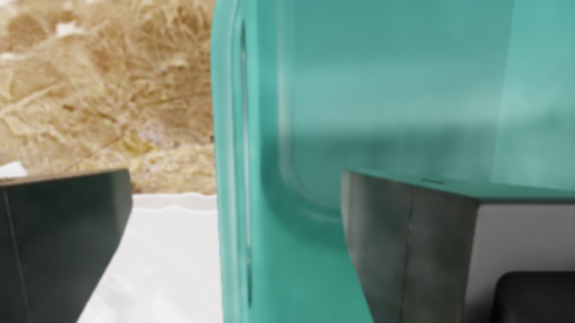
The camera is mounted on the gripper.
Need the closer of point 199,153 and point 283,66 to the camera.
Point 283,66
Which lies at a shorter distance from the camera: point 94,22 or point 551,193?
Point 551,193
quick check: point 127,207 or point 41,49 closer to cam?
Point 127,207
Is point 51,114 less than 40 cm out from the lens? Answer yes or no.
Yes
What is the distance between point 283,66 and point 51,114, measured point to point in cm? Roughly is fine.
Roughly 13 cm
